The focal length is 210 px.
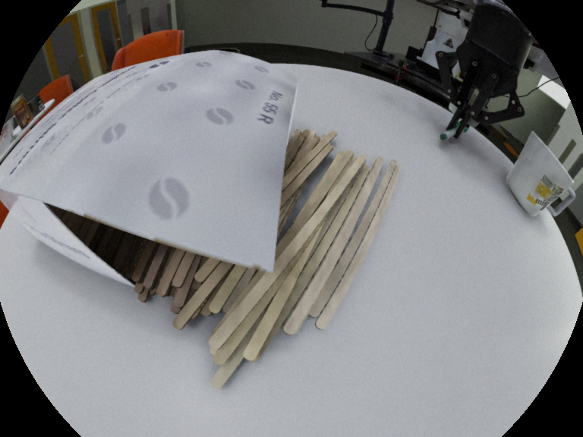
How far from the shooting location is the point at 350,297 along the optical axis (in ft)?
0.298

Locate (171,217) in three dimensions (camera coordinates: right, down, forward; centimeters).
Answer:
(-2.4, 0.0, 3.7)

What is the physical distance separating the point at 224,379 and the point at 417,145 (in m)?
0.245

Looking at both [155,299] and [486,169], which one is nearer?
[155,299]

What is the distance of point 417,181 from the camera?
0.484ft

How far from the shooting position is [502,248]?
0.116m

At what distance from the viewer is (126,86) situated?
67mm

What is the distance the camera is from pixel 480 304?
88mm

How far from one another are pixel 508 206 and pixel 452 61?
7.38 inches

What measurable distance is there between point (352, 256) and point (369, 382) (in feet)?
0.206

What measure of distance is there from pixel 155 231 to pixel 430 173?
0.201m

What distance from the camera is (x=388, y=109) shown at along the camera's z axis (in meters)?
0.233

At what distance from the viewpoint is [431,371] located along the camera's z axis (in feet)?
0.222

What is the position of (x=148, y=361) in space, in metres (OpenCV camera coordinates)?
(-0.064, 0.064, 0.062)

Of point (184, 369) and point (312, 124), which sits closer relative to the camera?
point (184, 369)

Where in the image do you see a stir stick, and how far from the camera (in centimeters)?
[270, 280], 8.1 centimeters

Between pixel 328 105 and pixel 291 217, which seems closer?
pixel 291 217

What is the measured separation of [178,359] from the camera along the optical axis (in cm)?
6.6
